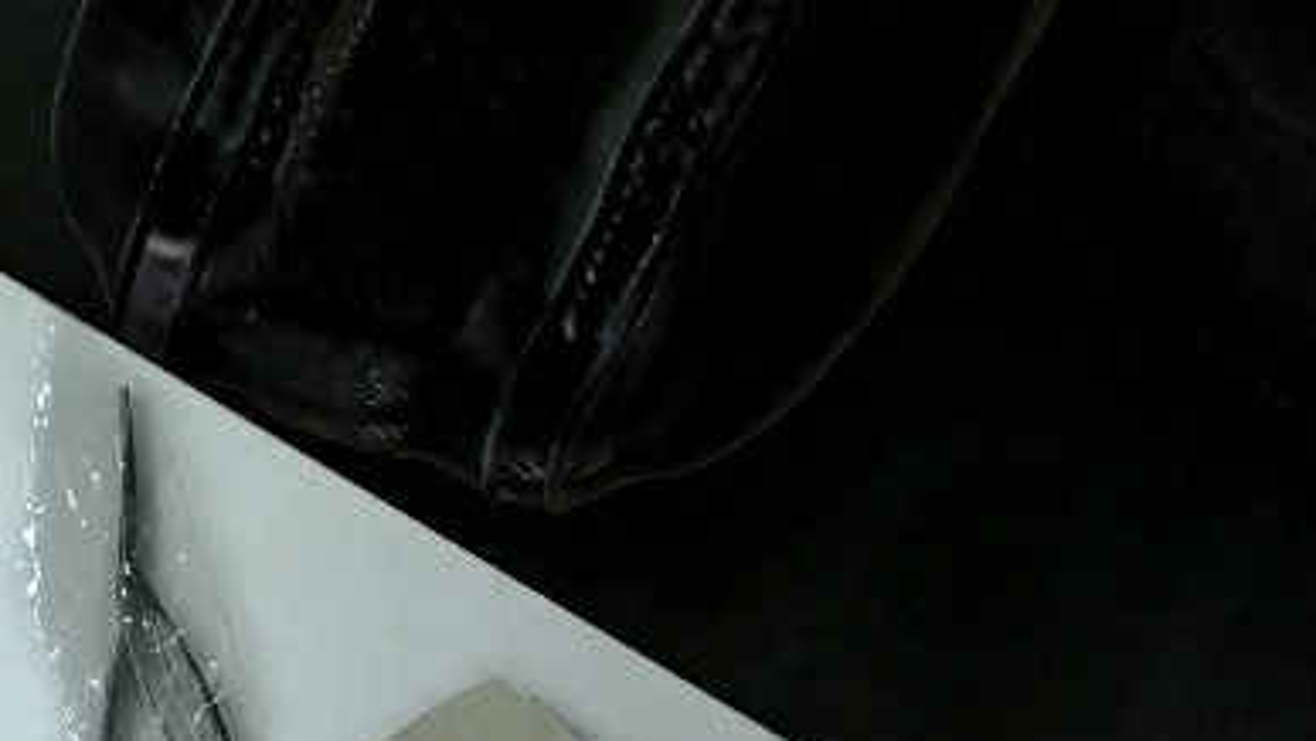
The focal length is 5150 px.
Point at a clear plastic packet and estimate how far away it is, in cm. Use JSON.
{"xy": [161, 664], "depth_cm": 182.7}
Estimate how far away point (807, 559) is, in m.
2.091
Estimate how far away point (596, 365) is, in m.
1.930
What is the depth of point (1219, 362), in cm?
210.1
